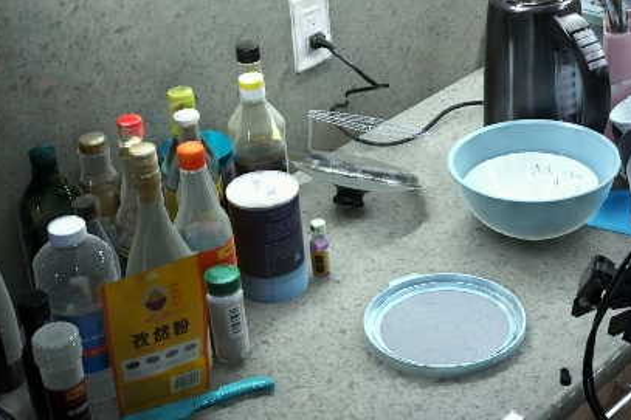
How wide should I open the fingers to get around the light blue bowl at x=569, y=146? (in feet) Format: JSON
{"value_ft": 0.6}
Could you check which is nearer to the camera, the light blue bowl at x=569, y=146 or the yellow seasoning packet at x=166, y=354? Format: JSON
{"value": "yellow seasoning packet"}
The spice jar at x=231, y=332 is how far from the camera? (in feet) Format: JSON
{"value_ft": 5.0}
